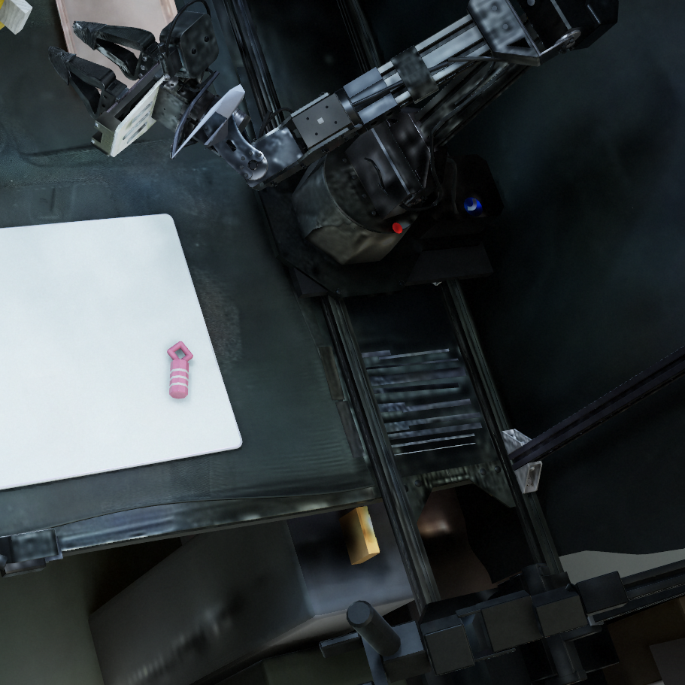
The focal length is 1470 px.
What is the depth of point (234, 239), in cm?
164.7
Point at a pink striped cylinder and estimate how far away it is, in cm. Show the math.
Pixel: (182, 385)
Edge pixels: (179, 341), (182, 398)
Apparent size = sqrt((182 - 179)^2 + (398 - 341)^2) = 57 px
True size: about 6.3 cm
Depth = focal length * true size / apparent size = 1470 * 6.3 / 57 = 162.5 cm
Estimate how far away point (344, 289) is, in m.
1.643
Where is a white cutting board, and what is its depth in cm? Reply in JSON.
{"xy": [8, 331], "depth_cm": 148.1}
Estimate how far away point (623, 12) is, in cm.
157.4
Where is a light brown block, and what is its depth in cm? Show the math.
Pixel: (352, 530)
Edge pixels: (352, 510), (366, 560)
Apparent size = sqrt((366 - 352)^2 + (560 - 510)^2) = 52 px
True size: about 5.7 cm
Depth = focal length * true size / apparent size = 1470 * 5.7 / 52 = 161.1 cm
